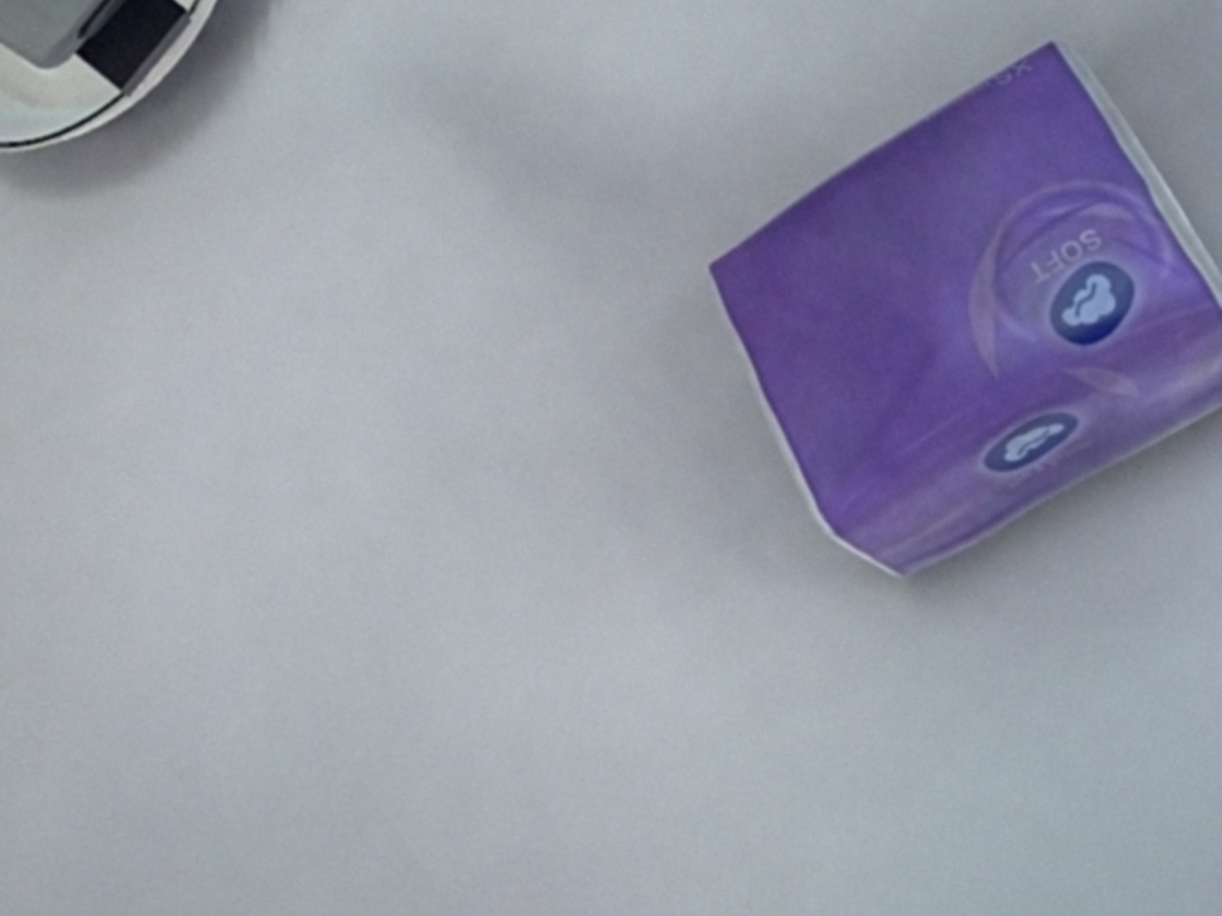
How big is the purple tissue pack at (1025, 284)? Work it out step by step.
Physical size: about 12.5 cm
Edge pixels: (770, 425), (1177, 201)
Size in the image = sqrt((1177 - 770)^2 + (425 - 201)^2) = 465 px
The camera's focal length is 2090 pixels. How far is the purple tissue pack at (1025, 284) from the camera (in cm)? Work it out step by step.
Depth = focal length * physical size / size in the image = 2090 * 12.5 / 465 = 56.2 cm
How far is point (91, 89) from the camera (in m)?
0.84
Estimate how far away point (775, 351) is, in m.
0.59
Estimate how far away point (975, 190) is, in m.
0.57
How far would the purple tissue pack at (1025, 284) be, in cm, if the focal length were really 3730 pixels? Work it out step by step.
Depth = focal length * physical size / size in the image = 3730 * 12.5 / 465 = 100.3 cm
